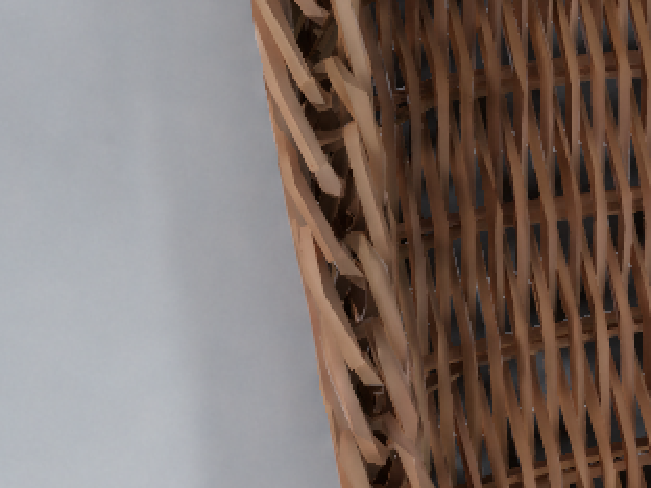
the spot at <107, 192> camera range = 20.8cm.
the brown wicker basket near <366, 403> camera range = 16.2cm.
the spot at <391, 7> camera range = 20.9cm.
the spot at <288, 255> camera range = 21.8cm.
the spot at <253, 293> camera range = 21.6cm.
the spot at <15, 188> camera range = 20.3cm.
